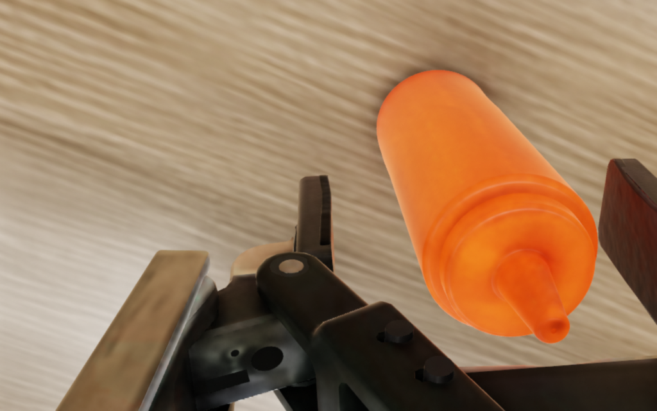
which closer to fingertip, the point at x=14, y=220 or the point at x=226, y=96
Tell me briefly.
Go with the point at x=226, y=96.
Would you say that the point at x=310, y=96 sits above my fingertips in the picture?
Yes.
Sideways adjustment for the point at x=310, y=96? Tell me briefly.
Probably 1.5 inches left.
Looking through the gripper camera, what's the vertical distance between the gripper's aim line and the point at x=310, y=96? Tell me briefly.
A correction of 0.3 inches up.
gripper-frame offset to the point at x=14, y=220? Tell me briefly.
It's 5.3 inches left, 1.3 inches down and 2.0 inches forward.
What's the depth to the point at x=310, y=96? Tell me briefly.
It's 8.4 inches away.
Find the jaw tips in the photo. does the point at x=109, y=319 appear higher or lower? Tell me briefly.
The point at x=109, y=319 is lower in the photo.
